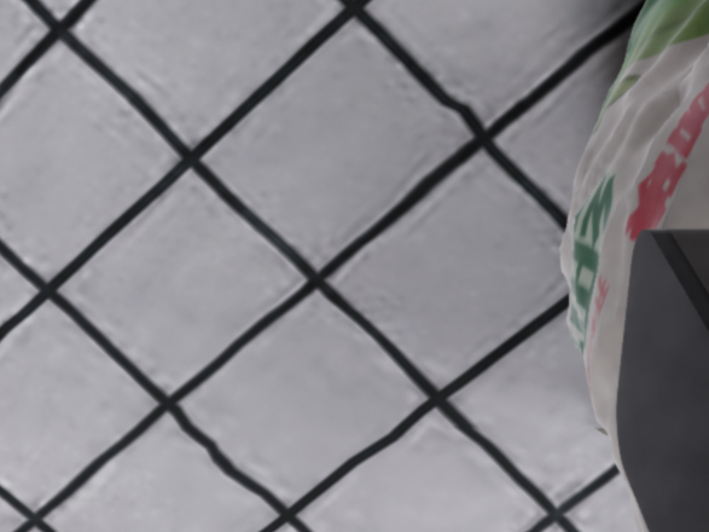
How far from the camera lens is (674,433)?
11.7 centimetres

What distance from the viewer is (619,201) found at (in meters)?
0.226

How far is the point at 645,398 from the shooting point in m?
0.125

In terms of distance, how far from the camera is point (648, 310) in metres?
0.124

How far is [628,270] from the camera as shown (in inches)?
8.45

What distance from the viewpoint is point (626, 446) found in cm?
13.2

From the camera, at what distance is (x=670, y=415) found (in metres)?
0.118

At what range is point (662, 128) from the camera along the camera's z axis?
0.719ft

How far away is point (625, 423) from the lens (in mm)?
132

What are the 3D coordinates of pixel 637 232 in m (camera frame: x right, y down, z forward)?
(0.039, -0.005, 0.214)
